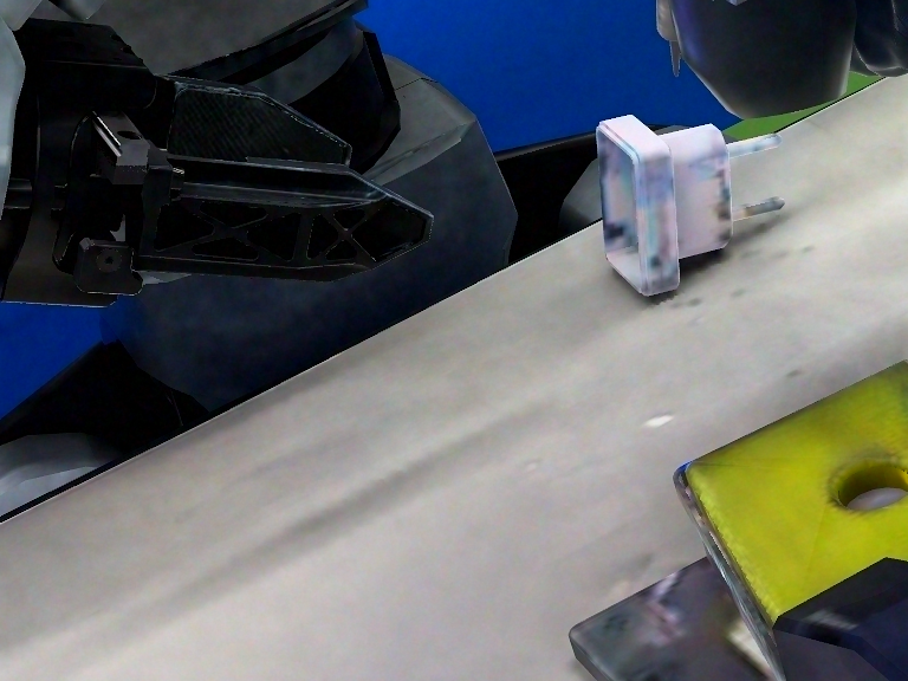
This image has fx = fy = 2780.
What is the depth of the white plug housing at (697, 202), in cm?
76.8
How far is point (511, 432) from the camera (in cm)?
71.4
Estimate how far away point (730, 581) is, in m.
0.589
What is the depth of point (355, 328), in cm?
85.9
